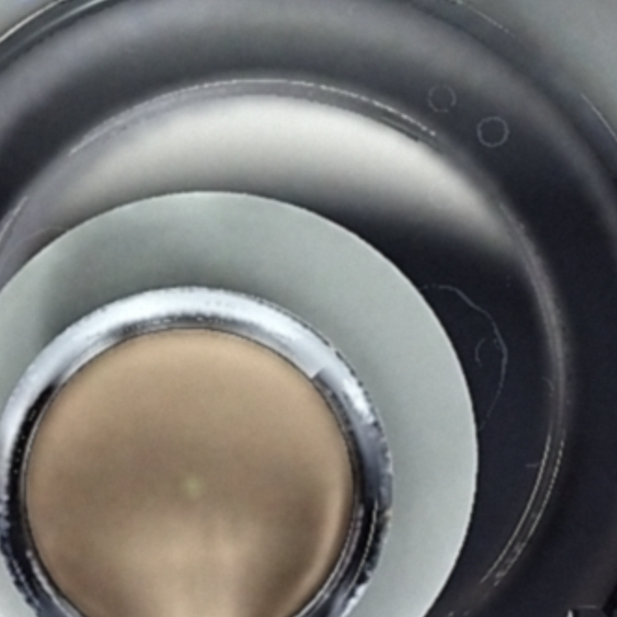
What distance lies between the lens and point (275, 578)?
151 millimetres

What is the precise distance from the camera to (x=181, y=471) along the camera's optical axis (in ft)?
0.49

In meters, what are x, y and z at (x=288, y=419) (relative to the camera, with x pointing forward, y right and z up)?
(0.150, -0.002, -0.012)

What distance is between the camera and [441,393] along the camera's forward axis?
177 mm

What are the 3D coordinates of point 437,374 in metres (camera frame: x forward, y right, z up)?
(0.177, 0.017, -0.009)

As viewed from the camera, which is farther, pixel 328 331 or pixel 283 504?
pixel 328 331

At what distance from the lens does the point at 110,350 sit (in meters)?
0.15

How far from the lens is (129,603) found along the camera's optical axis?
15.1cm

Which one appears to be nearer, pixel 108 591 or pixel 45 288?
pixel 108 591

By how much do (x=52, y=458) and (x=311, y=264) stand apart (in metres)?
0.04

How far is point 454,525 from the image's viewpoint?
17.8 cm

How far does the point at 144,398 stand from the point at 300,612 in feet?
0.10

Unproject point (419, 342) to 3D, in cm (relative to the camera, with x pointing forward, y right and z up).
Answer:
(17.7, 1.4, -0.4)

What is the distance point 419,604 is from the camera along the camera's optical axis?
179 millimetres

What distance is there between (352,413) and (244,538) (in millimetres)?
18

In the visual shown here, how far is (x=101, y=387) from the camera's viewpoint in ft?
0.49

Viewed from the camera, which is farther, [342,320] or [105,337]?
[342,320]

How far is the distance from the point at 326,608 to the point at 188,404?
0.090 ft

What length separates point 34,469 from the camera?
0.500 ft

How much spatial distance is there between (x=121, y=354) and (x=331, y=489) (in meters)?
0.03
